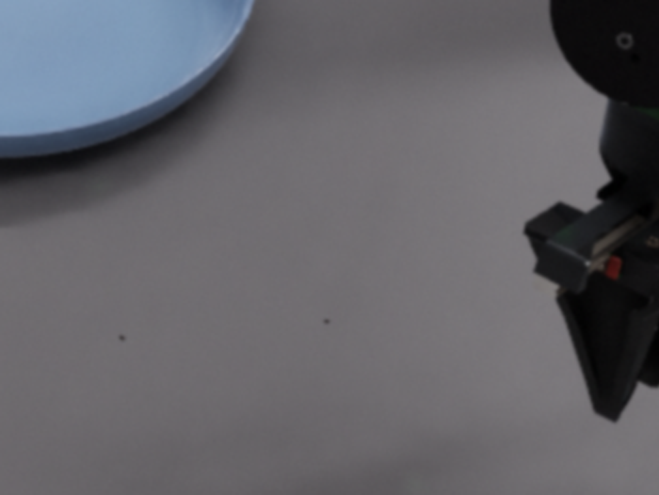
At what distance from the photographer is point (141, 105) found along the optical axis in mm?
1774

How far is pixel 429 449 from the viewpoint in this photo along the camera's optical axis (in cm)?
165.3

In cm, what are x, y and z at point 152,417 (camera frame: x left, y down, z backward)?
(6.8, 6.5, -167.4)

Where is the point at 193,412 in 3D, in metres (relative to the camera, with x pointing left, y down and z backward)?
(0.052, 0.063, -1.675)

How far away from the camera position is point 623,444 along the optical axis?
5.412ft

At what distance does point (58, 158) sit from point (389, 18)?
16.2 centimetres

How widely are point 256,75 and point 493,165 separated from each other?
11.7cm

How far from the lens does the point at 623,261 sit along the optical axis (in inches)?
56.71

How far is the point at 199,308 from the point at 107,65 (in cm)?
15.6

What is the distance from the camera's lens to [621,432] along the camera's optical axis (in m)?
1.655

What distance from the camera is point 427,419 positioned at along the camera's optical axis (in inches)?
65.58

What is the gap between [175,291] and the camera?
5.673 ft

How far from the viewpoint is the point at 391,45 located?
6.045ft

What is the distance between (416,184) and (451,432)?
0.486ft

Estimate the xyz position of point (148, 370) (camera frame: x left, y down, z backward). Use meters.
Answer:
(0.070, 0.047, -1.695)

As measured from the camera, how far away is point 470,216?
175.5 cm
